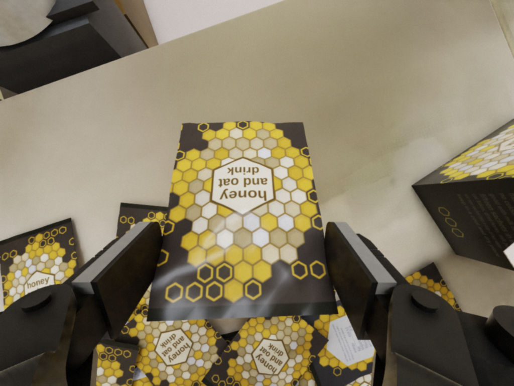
Prompt: What does the packet at (237, 208) measure across in centimetres? Round it.
Response: 8 centimetres

Prompt: Along the viewing direction, how far away is the packet at (237, 208) in centimetres? Round it.
Response: 10 centimetres

